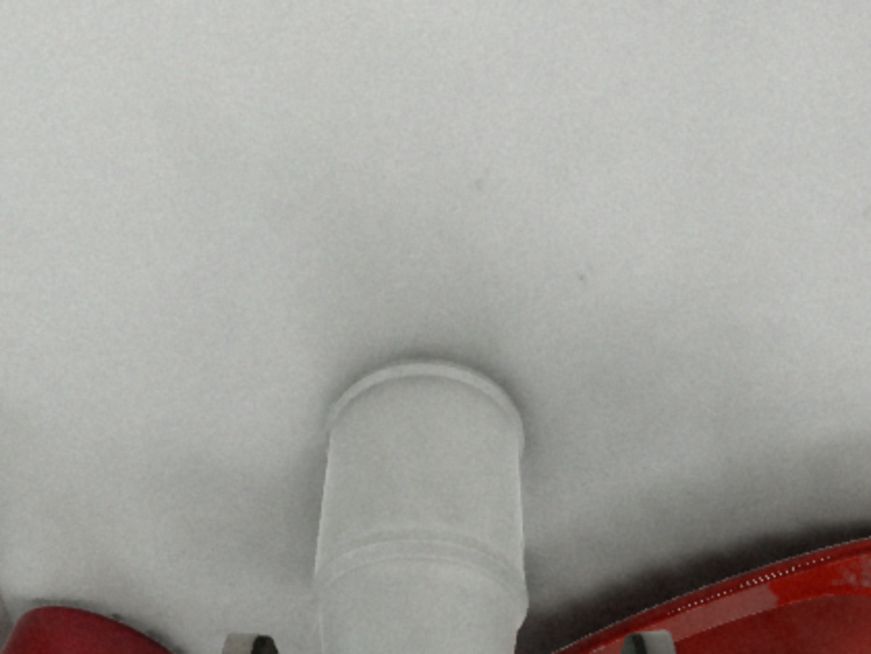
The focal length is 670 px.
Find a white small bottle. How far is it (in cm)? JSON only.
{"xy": [461, 607], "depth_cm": 9.7}
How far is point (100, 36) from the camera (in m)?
0.105
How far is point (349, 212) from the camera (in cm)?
12.5
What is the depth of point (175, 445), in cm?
15.6
